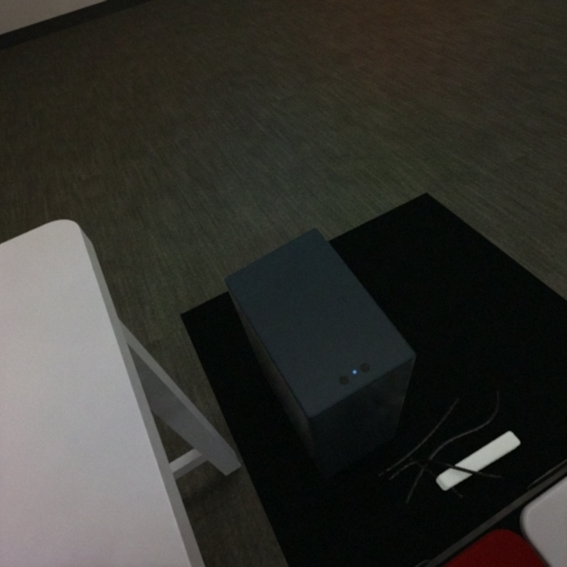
* **the power strip at [497, 446] depth (from camera):** 84 centimeters
* **the power strip at [497, 446] → pixel [480, 455] length:** 4 centimeters
* **excess range of pixel [480, 455] relative to the computer tower at [322, 306]:** 16 centimeters
* **pixel [127, 321]-pixel [29, 288] closer to camera:** pixel [29, 288]
* **farther of pixel [244, 236] and pixel [213, 547]:** pixel [244, 236]
* **pixel [285, 315] depth value:** 67 centimeters
* **pixel [200, 431] distance to camera:** 70 centimeters
* **estimated 3D distance, pixel [285, 315] to the computer tower at [322, 306]:** 7 centimeters
